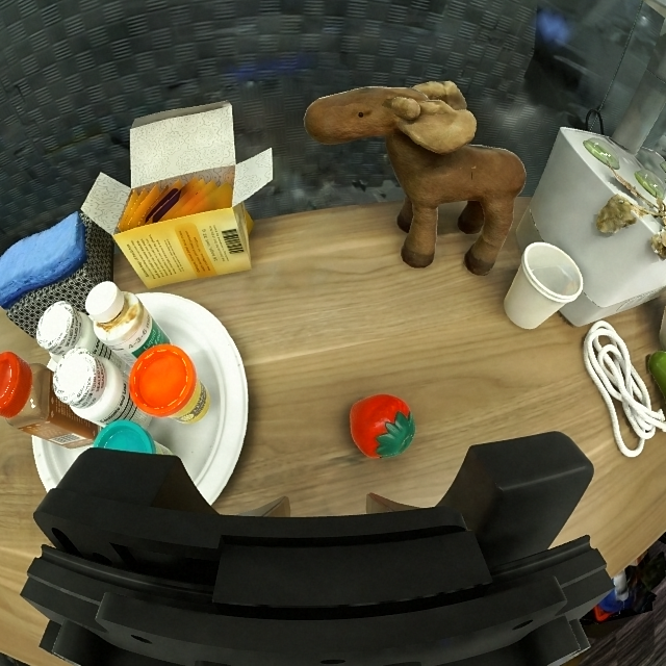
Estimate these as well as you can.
In the wrist camera view, aligning the jaws with the white indoor herb planter @ [612, 273] takes a move of two hundred forty-four millimetres right and ninety-three millimetres up.
The side-to-side move that centers the gripper on the brown toy moose @ [411, 114] is fifty-nine millimetres right.
For the fingers to line up with the red strawberry toy @ [374, 433], the hand should shift thirty-one millimetres right.
Measured from the fingertips, the white rope @ [626, 399] is two hundred ninety-three millimetres away.
The white paper cup @ [537, 299] has a depth from the camera of two hundred forty-seven millimetres.
Distance from the fingertips to the blue kitchen sponge @ [40, 271]: three hundred two millimetres.
The straight-line distance between the gripper tips and the surface at [622, 388] is two hundred ninety-three millimetres.
